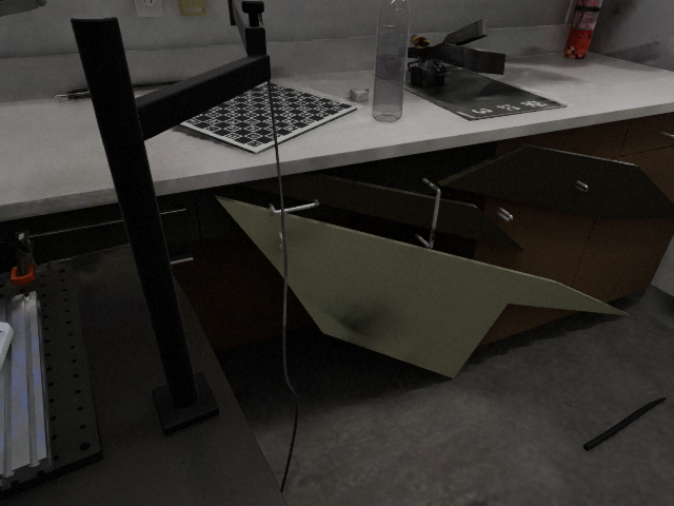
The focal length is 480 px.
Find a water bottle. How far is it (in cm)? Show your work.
Position in the image: (390, 81)
Endpoints: (375, 59), (406, 61)
Size in pixels = √((406 − 375)² + (61 − 59)²) = 31 px
Real size ≈ 6.9 cm
Distance = focal length × real size / size in pixels = 480 × 6.9 / 31 = 106.8 cm
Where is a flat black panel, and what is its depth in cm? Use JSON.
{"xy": [469, 95], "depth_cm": 132.1}
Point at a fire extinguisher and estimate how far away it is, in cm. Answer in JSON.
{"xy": [588, 10], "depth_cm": 167.2}
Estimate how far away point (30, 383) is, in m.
0.501
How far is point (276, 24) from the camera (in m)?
1.391
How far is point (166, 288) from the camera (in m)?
0.415
